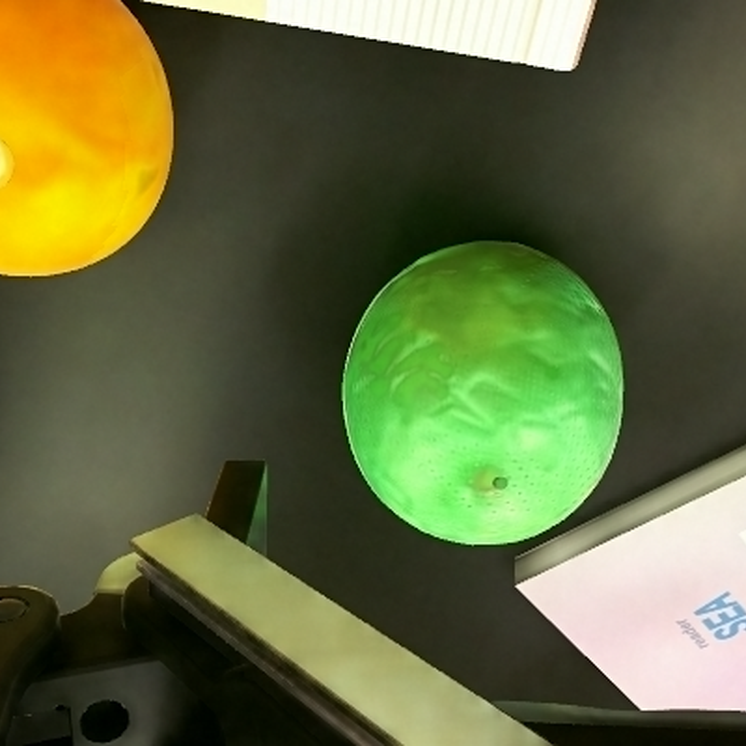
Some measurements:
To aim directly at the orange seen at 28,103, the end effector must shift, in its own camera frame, up.
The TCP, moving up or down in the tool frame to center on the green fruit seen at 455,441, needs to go 12 millimetres down.
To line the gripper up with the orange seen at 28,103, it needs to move 98 millimetres left.
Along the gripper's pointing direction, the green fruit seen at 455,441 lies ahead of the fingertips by 51 millimetres.
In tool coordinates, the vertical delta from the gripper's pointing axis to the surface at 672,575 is 99 millimetres down.
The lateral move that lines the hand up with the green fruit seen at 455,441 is 4 millimetres left.
